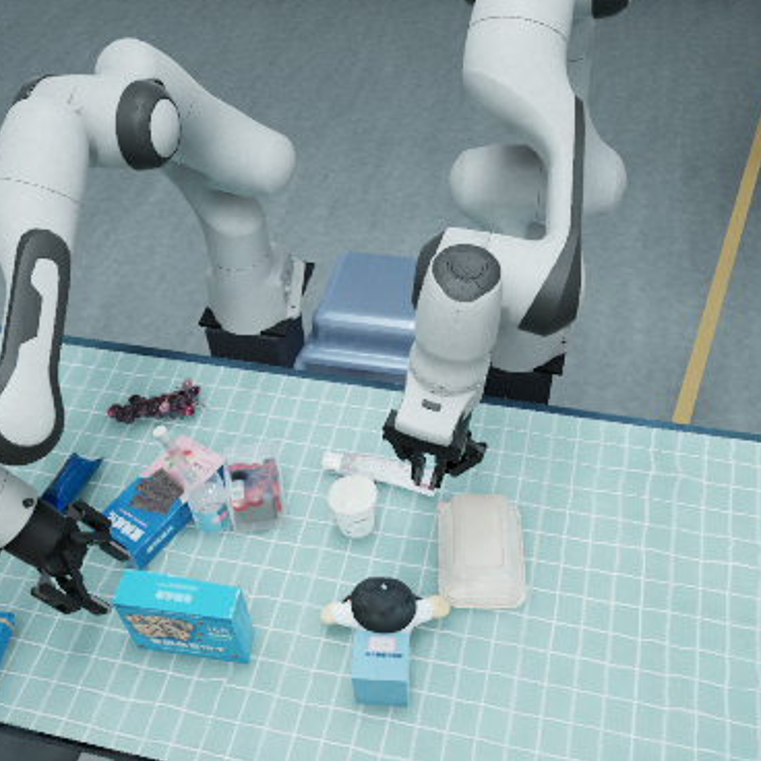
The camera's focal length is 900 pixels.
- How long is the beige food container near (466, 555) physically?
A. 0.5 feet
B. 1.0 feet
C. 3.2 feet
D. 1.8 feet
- A
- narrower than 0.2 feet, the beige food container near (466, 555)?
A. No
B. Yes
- A
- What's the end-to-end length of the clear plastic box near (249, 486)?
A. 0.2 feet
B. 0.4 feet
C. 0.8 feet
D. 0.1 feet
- B
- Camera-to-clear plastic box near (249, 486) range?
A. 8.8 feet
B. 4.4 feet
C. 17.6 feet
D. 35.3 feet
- B
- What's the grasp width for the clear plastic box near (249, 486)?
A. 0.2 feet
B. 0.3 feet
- B
